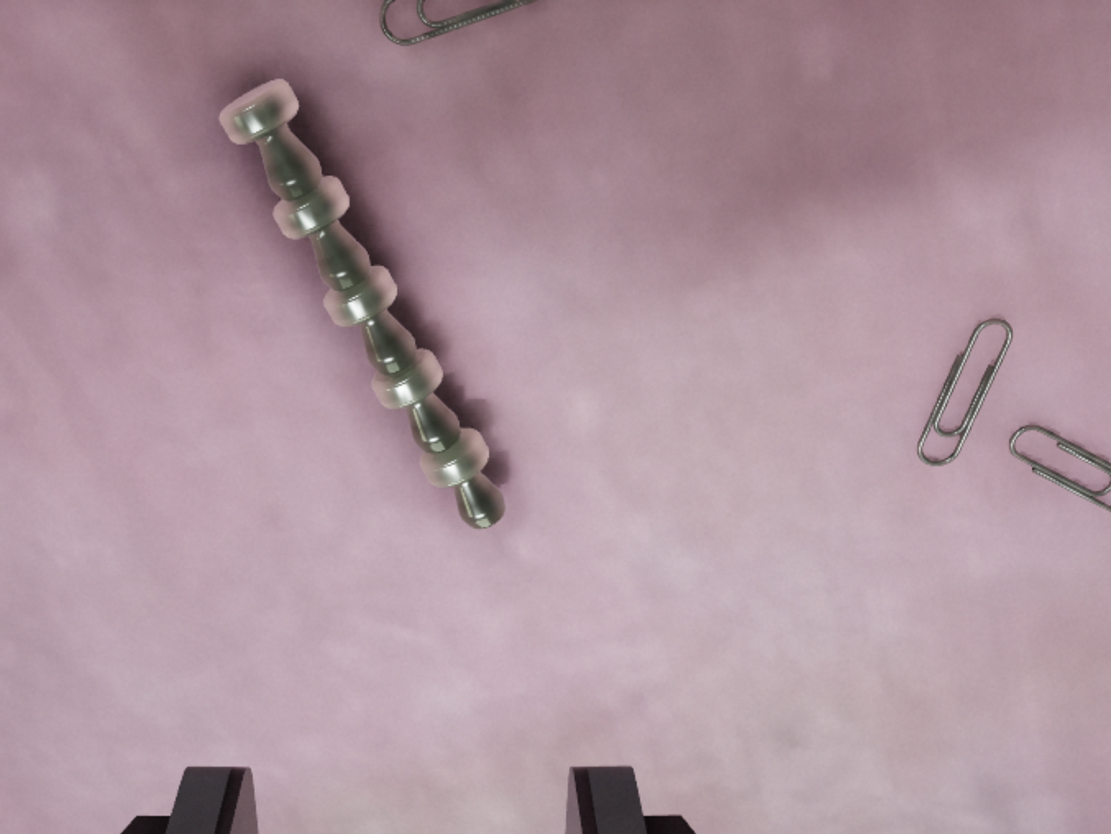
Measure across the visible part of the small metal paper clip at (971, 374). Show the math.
Actual size ≈ 2.8 cm
Endpoints: (930, 464), (998, 318)
Size in the image = √((998 - 930)² + (464 - 318)²) = 161 px
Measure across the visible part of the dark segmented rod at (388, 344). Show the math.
Actual size ≈ 8.1 cm
Endpoints: (248, 92), (489, 526)
Size in the image = √((489 - 248)² + (526 - 92)²) = 496 px
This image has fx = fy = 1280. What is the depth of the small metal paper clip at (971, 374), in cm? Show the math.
Distance = focal length · actual size / size in the image = 1280 · 2.8 / 161 = 22.3 cm
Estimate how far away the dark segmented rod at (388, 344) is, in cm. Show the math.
Distance = focal length · actual size / size in the image = 1280 · 8.1 / 496 = 20.9 cm
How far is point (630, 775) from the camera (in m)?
0.14
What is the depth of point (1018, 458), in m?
0.22
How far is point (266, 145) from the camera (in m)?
0.19
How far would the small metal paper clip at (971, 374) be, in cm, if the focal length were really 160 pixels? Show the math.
Distance = focal length · actual size / size in the image = 160 · 2.8 / 161 = 2.8 cm
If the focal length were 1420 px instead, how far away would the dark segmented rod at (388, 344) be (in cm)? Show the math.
Distance = focal length · actual size / size in the image = 1420 · 8.1 / 496 = 23.2 cm
